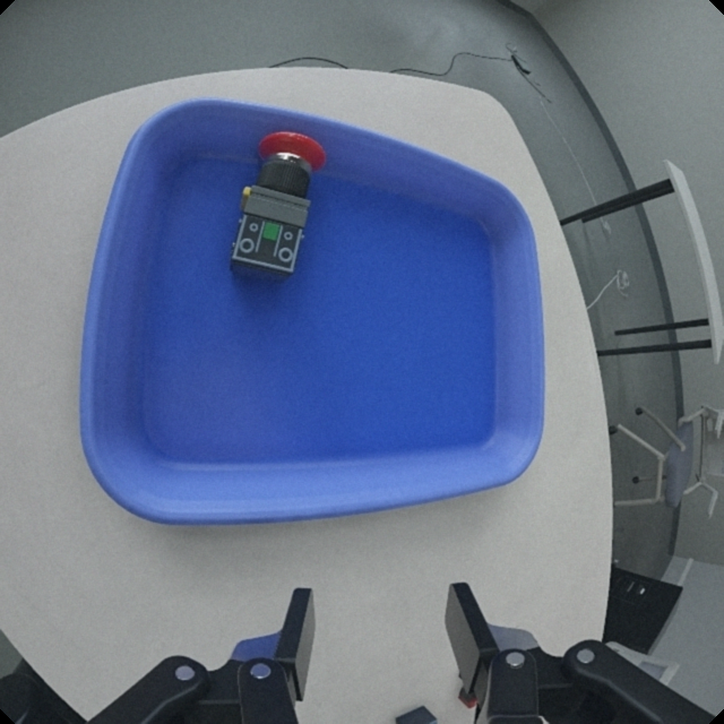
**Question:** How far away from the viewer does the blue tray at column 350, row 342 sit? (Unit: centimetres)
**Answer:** 20.0 centimetres or so.

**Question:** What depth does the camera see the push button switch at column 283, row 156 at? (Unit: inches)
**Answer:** That's 6.1 inches.

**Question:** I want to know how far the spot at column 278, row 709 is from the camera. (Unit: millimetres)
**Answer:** 45 millimetres from the camera.

